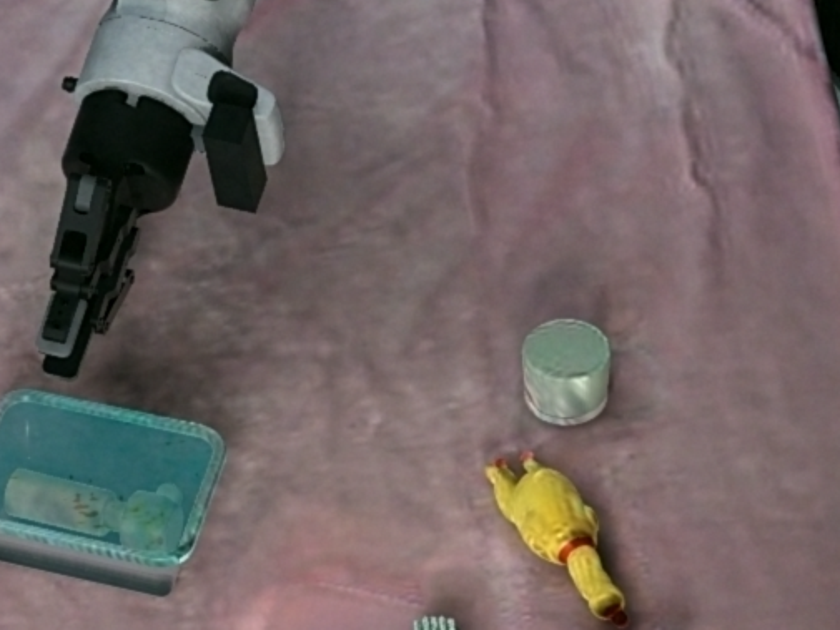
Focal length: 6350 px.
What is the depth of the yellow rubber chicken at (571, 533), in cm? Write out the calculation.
Physical size ≈ 4.2 cm
Edges: (542, 556), (596, 515)
Apparent size = sqrt((596 - 542)^2 + (556 - 515)^2) = 68 px
Distance from the camera = focal length * physical size / apparent size = 6350 * 4.2 / 68 = 392.2 cm
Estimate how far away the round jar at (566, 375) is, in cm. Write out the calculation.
Physical size ≈ 6.1 cm
Edges: (566, 319), (566, 416)
Apparent size = 416 - 319 = 97 px
Distance from the camera = focal length * physical size / apparent size = 6350 * 6.1 / 97 = 399.3 cm
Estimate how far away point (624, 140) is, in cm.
405.8
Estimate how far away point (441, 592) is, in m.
3.77
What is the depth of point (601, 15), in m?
4.15
